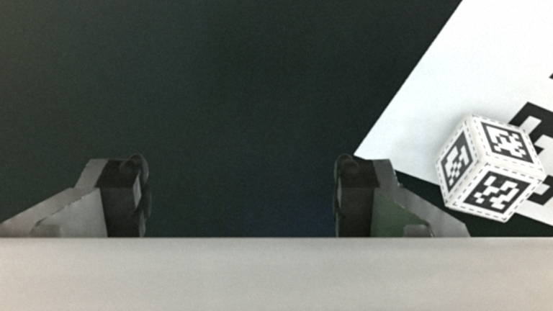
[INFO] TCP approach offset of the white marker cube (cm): 6.1
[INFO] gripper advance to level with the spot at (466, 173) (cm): 6.4
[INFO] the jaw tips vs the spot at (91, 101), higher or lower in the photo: lower
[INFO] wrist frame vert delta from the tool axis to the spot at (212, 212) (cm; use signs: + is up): -8.5
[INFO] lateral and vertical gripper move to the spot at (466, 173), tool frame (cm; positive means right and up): (8.6, -3.6)
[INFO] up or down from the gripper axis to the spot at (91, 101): down
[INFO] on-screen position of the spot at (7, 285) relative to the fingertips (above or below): below
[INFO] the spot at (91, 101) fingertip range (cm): 11.8
